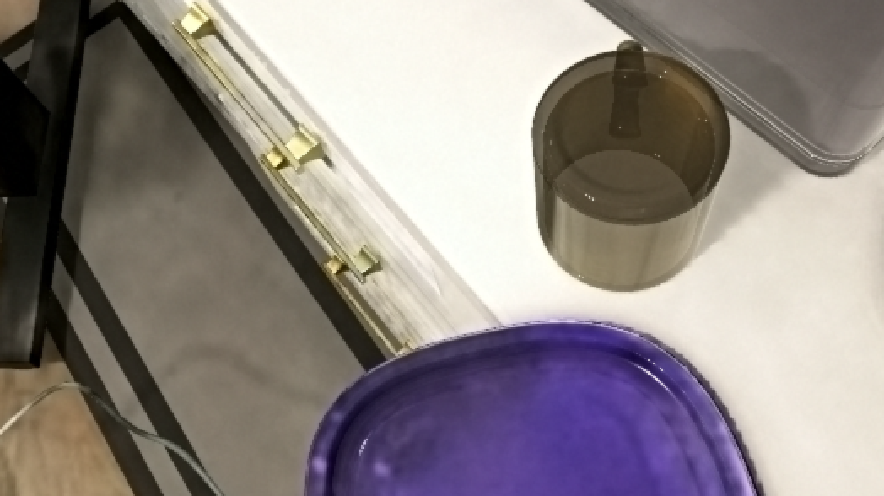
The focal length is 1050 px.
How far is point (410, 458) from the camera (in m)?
0.430
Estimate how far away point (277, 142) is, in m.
0.678
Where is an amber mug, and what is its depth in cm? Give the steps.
Pixel: (601, 127)
Edges: (531, 136), (715, 197)
Span in the image = √((715 − 531)² + (197 − 136)²) = 194 px
Actual span ≈ 6.8 cm
Distance from the camera = focal length × actual span ÷ span in the image = 1050 × 6.8 ÷ 194 = 36.8 cm
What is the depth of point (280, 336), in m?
1.440
